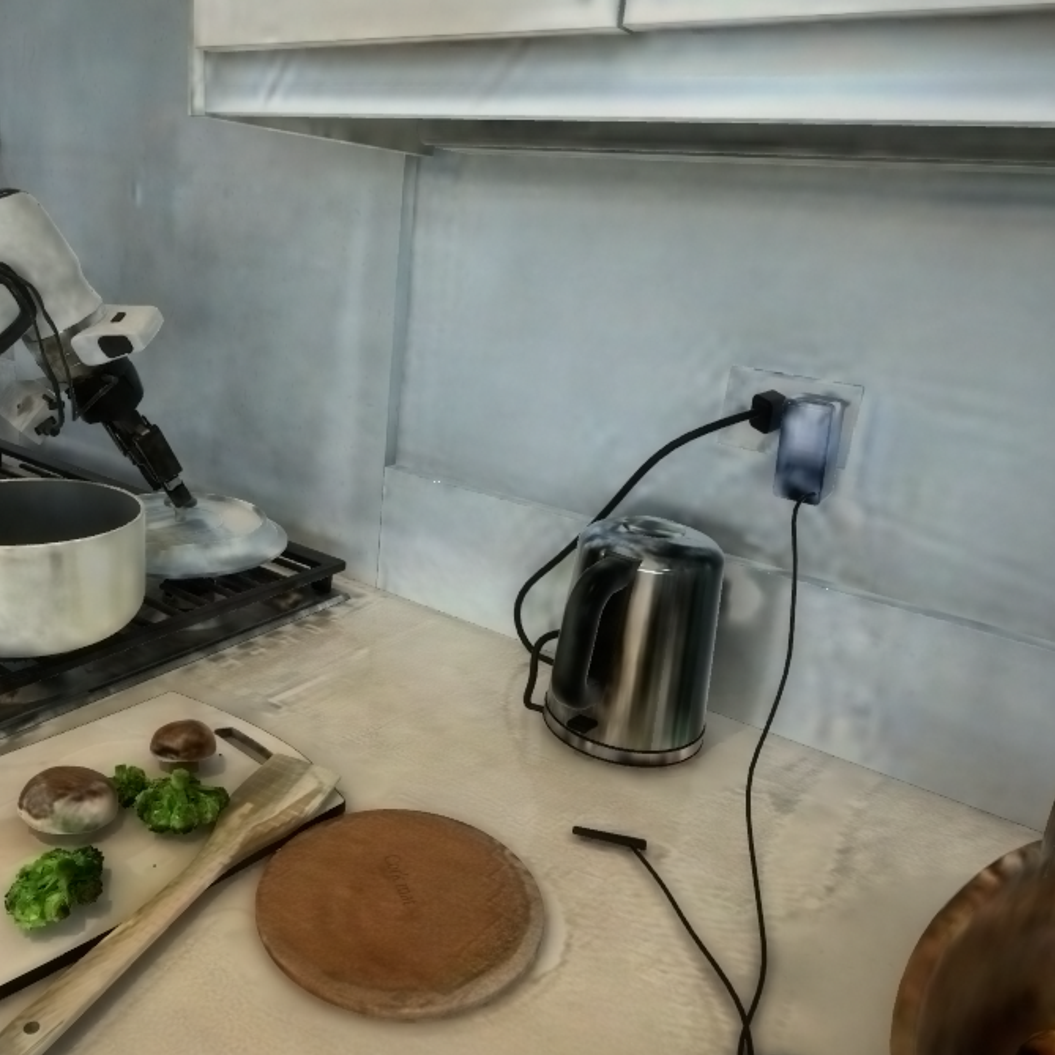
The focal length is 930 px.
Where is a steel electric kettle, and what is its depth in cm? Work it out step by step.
Location: (630, 607)
Edges: (617, 750), (666, 519)
Apparent span = sqrt((666 - 617)^2 + (750 - 519)^2) = 236 px
Physical span ≈ 20.0 cm
Distance = focal length * physical span / apparent span = 930 * 20.0 / 236 = 78.8 cm
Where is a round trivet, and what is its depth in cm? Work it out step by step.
Location: (383, 929)
Edges: (255, 913), (544, 913)
Apparent span = 544 - 255 = 289 px
Physical span ≈ 18.4 cm
Distance = focal length * physical span / apparent span = 930 * 18.4 / 289 = 59.2 cm
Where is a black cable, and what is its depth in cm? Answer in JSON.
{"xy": [740, 1052], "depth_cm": 51.1}
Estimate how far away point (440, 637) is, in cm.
100.2
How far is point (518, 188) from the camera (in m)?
0.92
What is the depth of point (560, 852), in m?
0.67
